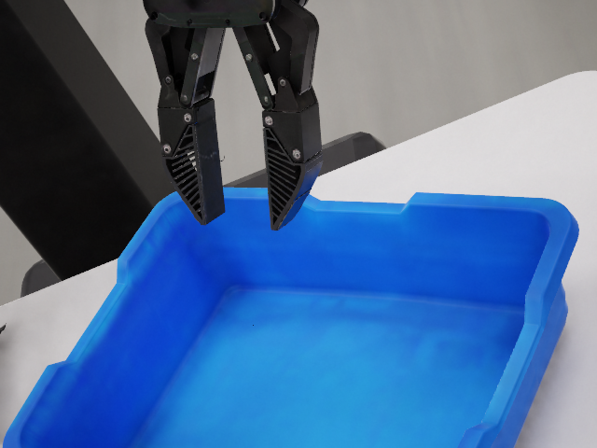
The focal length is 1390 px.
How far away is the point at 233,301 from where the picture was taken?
0.986 meters

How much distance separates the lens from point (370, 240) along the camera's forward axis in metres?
0.896

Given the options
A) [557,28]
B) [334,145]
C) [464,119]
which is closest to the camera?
[464,119]

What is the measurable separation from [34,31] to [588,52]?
3.639 feet

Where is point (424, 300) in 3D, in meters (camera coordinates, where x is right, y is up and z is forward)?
(0.082, -0.049, 0.902)

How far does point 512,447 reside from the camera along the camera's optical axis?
0.775 meters

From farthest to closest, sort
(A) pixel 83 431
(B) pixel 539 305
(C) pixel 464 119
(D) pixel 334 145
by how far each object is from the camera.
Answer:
(D) pixel 334 145, (C) pixel 464 119, (A) pixel 83 431, (B) pixel 539 305

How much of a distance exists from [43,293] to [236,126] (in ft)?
4.847

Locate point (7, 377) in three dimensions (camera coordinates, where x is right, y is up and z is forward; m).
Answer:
(-0.218, -0.115, 1.043)

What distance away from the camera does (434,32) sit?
8.163 feet

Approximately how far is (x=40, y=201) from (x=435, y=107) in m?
0.953

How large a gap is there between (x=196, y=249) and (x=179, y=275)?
2.4cm

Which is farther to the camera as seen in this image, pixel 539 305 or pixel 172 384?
pixel 172 384

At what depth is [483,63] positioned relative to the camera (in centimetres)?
235.7

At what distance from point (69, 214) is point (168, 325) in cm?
63.5

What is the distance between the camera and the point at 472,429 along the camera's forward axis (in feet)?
2.330

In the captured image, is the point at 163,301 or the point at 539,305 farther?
the point at 163,301

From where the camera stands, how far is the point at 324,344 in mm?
915

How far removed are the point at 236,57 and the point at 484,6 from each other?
52.1 cm

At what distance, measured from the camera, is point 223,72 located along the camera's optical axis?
2709 millimetres

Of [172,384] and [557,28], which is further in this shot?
[557,28]

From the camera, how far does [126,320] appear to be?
36.70 inches

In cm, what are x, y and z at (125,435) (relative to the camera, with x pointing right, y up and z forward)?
(-11.5, -14.0, 92.3)
